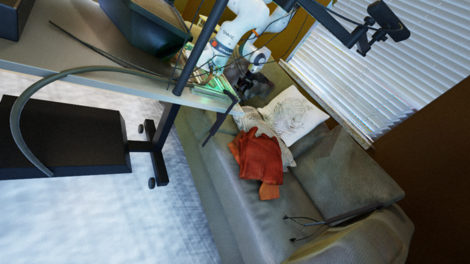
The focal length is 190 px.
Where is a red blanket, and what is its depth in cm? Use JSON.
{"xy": [263, 163], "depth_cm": 107.0}
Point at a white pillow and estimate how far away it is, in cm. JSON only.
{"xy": [298, 110], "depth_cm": 142.0}
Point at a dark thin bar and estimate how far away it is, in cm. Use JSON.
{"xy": [355, 211], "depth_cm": 103.9}
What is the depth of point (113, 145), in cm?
107.1
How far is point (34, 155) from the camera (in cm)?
82.9
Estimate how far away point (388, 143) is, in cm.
142.4
